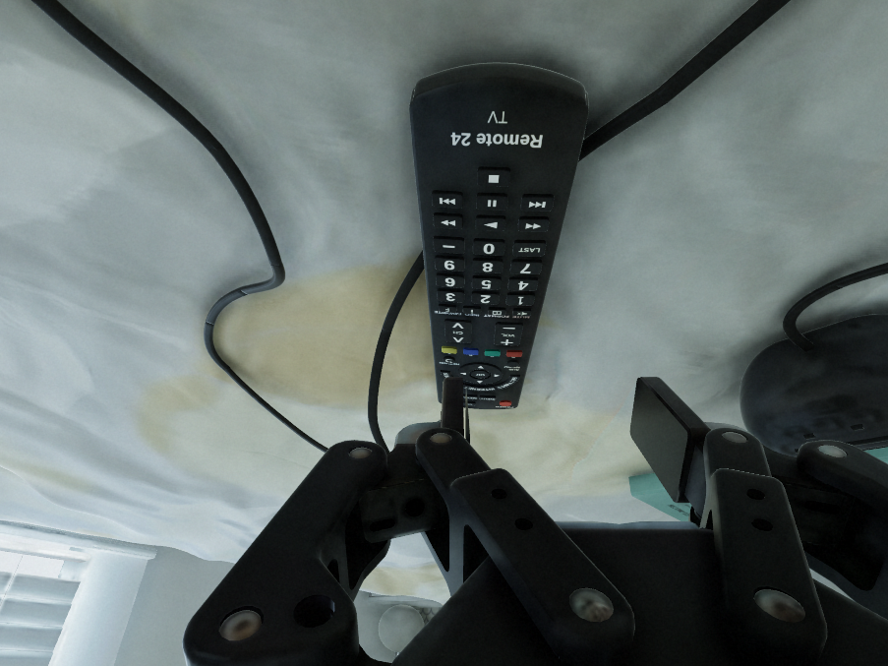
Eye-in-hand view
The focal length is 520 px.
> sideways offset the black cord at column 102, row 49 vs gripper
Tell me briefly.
Something like 12.7 centimeters left.
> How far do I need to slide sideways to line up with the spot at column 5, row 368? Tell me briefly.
Approximately 32.8 centimeters left.
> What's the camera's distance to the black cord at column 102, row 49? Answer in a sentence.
Its depth is about 14.0 centimeters.
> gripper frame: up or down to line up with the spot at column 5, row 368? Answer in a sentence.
Move down.
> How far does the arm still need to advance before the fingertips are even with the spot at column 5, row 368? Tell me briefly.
Looks like 16.0 centimeters.
